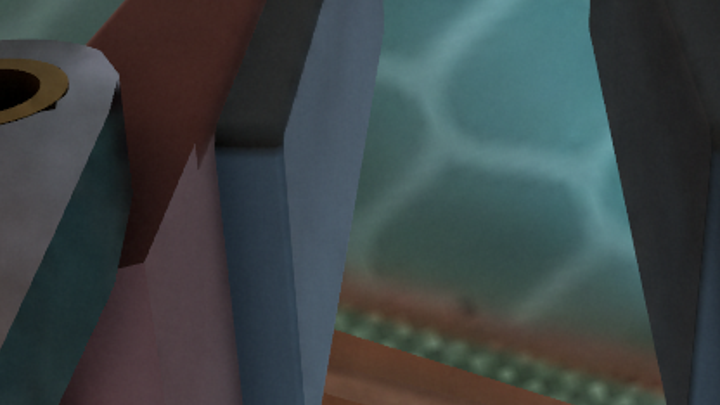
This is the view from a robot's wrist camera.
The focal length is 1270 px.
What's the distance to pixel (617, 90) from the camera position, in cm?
9.1
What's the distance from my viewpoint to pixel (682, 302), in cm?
6.2
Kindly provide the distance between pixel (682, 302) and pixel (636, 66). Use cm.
2.2
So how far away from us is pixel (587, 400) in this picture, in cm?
16.0
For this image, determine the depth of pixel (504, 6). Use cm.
14.1
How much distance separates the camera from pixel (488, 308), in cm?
15.6
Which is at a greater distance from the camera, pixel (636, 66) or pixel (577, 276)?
pixel (577, 276)
